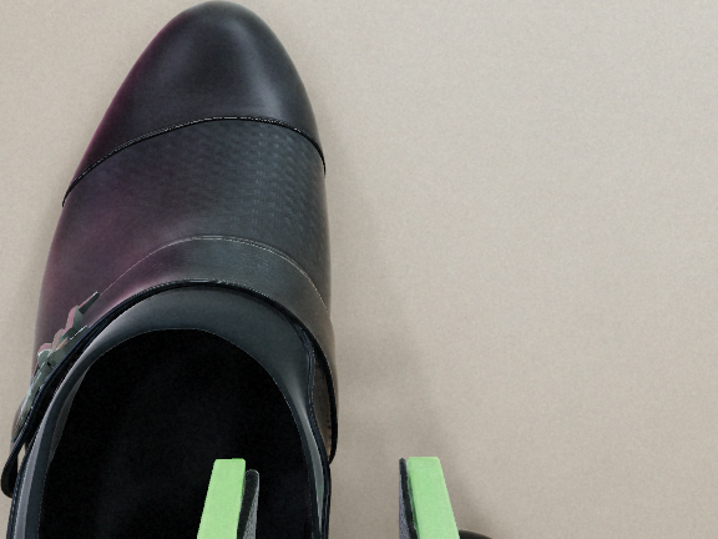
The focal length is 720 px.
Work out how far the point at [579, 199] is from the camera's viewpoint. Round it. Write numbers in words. thirty centimetres
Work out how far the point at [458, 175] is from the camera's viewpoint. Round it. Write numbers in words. twenty-nine centimetres
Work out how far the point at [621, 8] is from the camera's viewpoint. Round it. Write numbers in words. thirty-four centimetres
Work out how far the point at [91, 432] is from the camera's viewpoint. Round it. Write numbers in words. twenty-one centimetres
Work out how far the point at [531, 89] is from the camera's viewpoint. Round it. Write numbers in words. thirty-two centimetres
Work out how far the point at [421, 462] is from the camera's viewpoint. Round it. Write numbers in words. fifteen centimetres
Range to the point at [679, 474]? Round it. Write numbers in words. twenty-six centimetres
